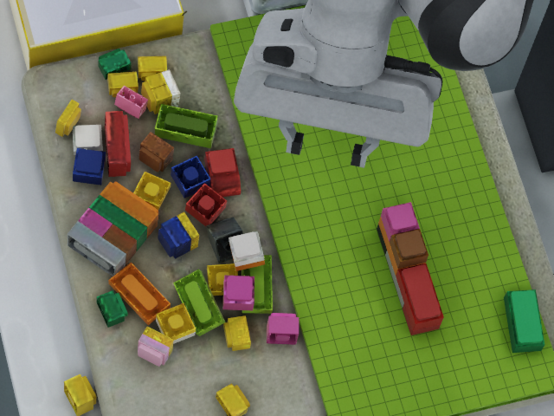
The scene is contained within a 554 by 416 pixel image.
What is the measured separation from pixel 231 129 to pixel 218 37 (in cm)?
11.2

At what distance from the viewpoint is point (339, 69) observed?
81.66 inches

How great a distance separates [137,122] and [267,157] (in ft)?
0.49

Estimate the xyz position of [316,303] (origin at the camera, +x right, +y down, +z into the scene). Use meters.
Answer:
(0.042, 0.102, 2.265)

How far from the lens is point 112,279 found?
225.3 cm

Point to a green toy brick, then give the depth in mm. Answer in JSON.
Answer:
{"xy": [525, 339], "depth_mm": 2244}

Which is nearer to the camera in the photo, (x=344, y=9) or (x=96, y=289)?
(x=344, y=9)

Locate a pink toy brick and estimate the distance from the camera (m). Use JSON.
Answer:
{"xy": [276, 327], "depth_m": 2.226}

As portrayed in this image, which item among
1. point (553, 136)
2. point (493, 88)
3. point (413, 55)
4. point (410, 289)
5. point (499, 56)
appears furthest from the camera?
point (493, 88)

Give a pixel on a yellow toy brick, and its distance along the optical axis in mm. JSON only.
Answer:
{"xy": [228, 397], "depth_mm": 2206}

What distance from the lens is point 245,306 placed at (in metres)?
2.24

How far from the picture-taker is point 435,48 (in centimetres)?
200.9

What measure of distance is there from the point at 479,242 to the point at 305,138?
0.22 meters

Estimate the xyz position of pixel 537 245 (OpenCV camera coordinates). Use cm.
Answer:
(28.5, 4.1, 232.6)

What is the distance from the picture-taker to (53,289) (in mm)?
2305

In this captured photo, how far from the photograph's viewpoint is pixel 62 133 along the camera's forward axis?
7.621 ft

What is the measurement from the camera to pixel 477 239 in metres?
2.31

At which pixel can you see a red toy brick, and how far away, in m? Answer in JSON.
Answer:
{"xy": [217, 165], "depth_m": 2.306}

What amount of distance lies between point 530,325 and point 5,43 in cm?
67.9

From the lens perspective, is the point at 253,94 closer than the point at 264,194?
Yes

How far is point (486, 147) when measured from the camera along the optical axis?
237.0 cm
